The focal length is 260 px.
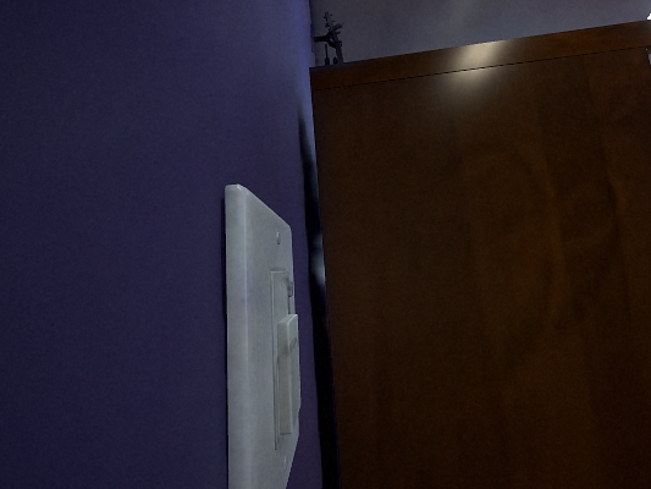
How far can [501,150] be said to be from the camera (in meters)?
0.30

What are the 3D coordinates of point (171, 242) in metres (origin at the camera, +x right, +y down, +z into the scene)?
(-0.035, 0.000, 0.057)

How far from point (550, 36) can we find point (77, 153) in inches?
18.60

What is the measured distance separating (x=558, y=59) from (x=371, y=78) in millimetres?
216

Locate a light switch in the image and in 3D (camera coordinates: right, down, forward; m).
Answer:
[274, 378], at (-0.020, 0.052, 0.098)

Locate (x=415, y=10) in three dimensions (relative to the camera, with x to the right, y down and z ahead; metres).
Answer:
(0.454, -1.188, 1.330)

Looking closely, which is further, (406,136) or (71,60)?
(406,136)

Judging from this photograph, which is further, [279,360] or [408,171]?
[408,171]

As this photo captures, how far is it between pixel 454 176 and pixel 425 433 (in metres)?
0.28

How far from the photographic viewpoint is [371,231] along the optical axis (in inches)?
11.92

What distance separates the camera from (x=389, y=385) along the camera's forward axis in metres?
0.28

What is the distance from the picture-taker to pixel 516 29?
1509 mm

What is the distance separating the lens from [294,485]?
0.518 ft

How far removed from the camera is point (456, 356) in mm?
283

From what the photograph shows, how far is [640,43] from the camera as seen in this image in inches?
12.18

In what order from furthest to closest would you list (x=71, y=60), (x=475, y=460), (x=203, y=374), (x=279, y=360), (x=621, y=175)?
1. (x=621, y=175)
2. (x=475, y=460)
3. (x=279, y=360)
4. (x=203, y=374)
5. (x=71, y=60)

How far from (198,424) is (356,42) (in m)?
1.86

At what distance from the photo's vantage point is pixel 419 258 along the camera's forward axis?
0.973 ft
